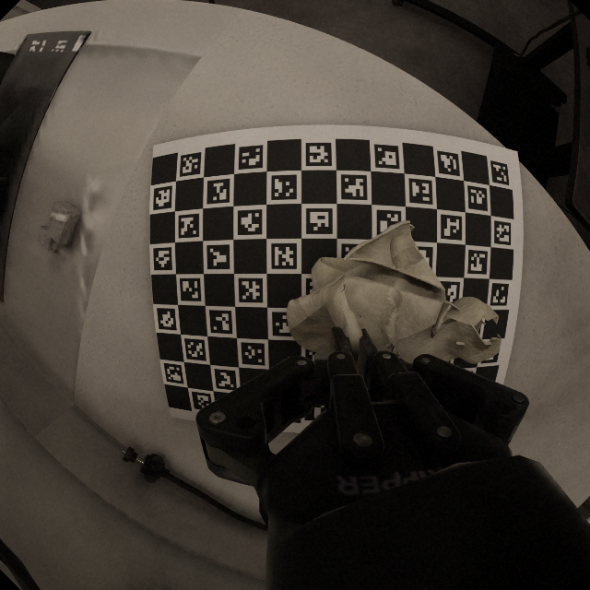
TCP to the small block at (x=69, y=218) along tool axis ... 10.5cm
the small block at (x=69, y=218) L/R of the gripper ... Left
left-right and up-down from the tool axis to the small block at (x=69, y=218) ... Left by 30.2cm; up by 9.4cm
